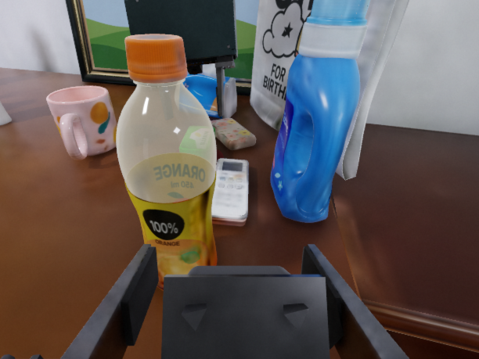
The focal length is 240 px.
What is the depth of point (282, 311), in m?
0.04
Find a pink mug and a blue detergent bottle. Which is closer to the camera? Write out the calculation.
Pink mug: at (87, 120), depth ≈ 39.2 cm
Blue detergent bottle: at (322, 113), depth ≈ 23.1 cm
Compare the depths: 23.1 < 39.2
Closer: blue detergent bottle
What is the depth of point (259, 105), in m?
0.57
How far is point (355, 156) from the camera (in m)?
0.38
